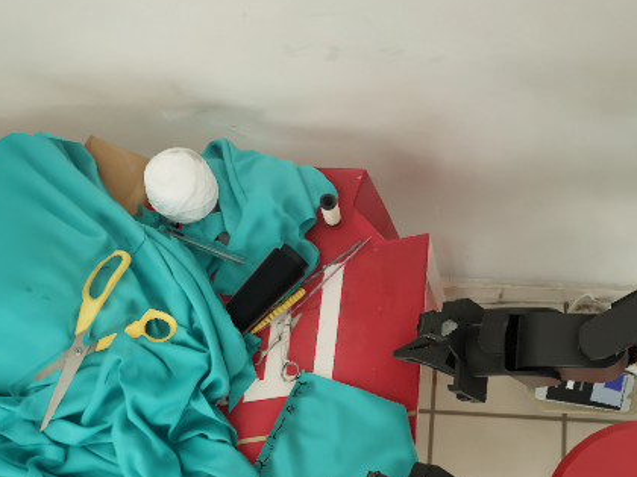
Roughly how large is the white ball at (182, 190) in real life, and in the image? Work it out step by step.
True size ~ 9.1 cm
Opposite edges: (163, 151), (197, 220)
Apparent size = sqrt((197 - 163)**2 + (220 - 151)**2) = 77 px
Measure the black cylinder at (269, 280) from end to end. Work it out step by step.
True size ~ 10.8 cm
Opposite edges: (230, 320), (298, 252)
Apparent size = sqrt((298 - 230)**2 + (320 - 252)**2) = 96 px
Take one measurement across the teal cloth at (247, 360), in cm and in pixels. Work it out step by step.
True size ~ 7.6 cm
Opposite edges: (239, 399), (254, 334)
Apparent size = sqrt((254 - 239)**2 + (399 - 334)**2) = 67 px
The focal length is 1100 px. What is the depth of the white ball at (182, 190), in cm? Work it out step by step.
Depth = focal length * true size / apparent size = 1100 * 9.1 / 77 = 130.0 cm
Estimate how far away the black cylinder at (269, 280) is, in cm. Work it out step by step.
Depth = focal length * true size / apparent size = 1100 * 10.8 / 96 = 123.8 cm
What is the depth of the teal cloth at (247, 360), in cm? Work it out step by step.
Depth = focal length * true size / apparent size = 1100 * 7.6 / 67 = 124.8 cm
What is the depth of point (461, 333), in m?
1.152
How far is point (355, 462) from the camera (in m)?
1.213
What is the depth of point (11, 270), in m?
1.224
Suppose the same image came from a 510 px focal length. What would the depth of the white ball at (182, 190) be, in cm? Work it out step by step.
Depth = focal length * true size / apparent size = 510 * 9.1 / 77 = 60.3 cm
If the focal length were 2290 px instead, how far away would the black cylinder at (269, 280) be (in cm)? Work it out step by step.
Depth = focal length * true size / apparent size = 2290 * 10.8 / 96 = 257.6 cm
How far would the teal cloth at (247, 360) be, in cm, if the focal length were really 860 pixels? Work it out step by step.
Depth = focal length * true size / apparent size = 860 * 7.6 / 67 = 97.6 cm
